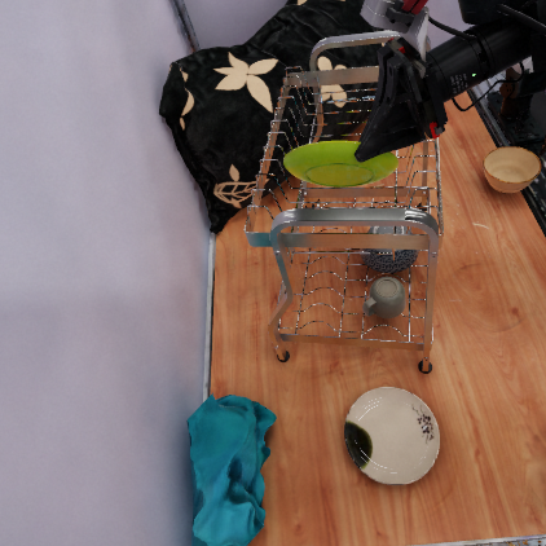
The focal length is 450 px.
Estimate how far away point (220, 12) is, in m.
1.188
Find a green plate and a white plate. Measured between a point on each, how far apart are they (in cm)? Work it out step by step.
Green plate: pixel (312, 170), depth: about 58.6 cm
White plate: pixel (382, 439), depth: about 74.8 cm
Difference across the image: about 43.5 cm
Depth difference = 74.8 - 58.6 = 16.2 cm
Distance = sqrt(difference across the image^2 + depth difference^2) = sqrt(43.5^2 + 16.2^2) = 46.4 cm
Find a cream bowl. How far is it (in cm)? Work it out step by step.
Location: (510, 176)
Opposite edges: (489, 182), (532, 152)
Span in the image = sqrt((532 - 489)^2 + (182 - 152)^2) = 52 px
Real span: about 11.6 cm
Depth = focal length * real span / span in the image = 450 * 11.6 / 52 = 100.4 cm
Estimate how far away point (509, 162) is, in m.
1.019
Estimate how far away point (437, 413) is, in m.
0.760
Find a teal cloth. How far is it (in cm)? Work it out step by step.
Location: (227, 525)
Opposite edges: (192, 489), (265, 488)
Span in the image = sqrt((265 - 192)^2 + (489 - 488)^2) = 73 px
Real span: about 11.3 cm
Depth = focal length * real span / span in the image = 450 * 11.3 / 73 = 69.7 cm
